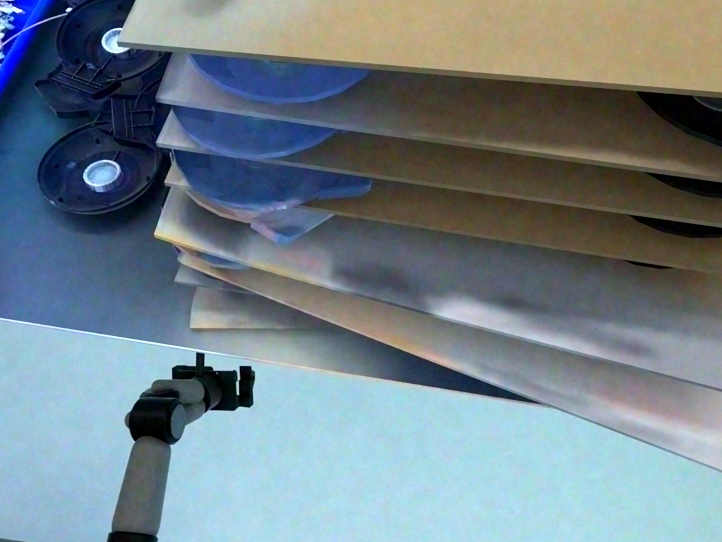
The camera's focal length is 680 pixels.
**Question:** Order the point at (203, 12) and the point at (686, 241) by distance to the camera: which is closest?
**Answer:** the point at (203, 12)

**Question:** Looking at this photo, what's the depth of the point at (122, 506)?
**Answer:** 34.4 in

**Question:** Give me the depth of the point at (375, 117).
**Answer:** 14.7 in

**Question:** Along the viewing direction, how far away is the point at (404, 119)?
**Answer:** 14.7 in

